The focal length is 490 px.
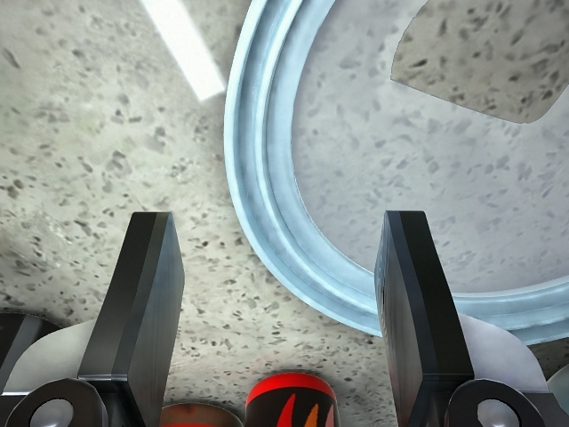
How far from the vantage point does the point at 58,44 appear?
132mm

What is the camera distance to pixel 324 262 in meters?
0.180

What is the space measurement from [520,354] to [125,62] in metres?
0.119

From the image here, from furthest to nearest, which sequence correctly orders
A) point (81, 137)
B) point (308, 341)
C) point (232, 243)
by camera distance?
point (308, 341)
point (232, 243)
point (81, 137)

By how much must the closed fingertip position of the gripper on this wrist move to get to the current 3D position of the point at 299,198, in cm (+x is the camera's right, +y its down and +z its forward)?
(0.6, -1.0, 5.7)

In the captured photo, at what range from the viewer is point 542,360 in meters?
0.235

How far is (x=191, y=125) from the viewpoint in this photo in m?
0.149

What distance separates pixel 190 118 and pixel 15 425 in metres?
0.103

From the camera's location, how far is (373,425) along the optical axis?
27.0 cm

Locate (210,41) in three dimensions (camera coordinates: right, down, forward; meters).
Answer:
(-0.020, -0.047, 0.133)

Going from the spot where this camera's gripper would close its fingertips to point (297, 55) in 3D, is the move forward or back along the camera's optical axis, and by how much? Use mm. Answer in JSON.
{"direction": "forward", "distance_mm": 27}

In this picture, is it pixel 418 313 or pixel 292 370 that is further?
pixel 292 370

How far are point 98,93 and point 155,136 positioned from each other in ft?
0.066

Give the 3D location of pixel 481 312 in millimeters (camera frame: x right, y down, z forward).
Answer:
(80, 40, 198)

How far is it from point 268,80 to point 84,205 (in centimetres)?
8.2

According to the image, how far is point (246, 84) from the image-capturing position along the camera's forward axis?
0.134 metres

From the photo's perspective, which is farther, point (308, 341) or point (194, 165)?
point (308, 341)

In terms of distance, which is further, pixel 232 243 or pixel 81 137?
pixel 232 243

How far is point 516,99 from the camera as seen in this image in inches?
5.77

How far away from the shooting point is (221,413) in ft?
0.804

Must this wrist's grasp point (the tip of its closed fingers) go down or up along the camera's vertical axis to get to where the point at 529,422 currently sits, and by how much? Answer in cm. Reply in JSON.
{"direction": "down", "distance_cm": 2.1}

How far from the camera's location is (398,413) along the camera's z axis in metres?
0.084

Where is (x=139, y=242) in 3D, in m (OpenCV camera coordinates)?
(-0.026, 0.005, 0.088)

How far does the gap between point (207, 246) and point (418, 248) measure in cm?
10.8

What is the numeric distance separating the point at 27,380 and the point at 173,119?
9.3 cm

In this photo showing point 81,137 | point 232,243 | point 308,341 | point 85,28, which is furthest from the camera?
point 308,341

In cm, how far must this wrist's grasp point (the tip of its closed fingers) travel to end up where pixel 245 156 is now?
5.1
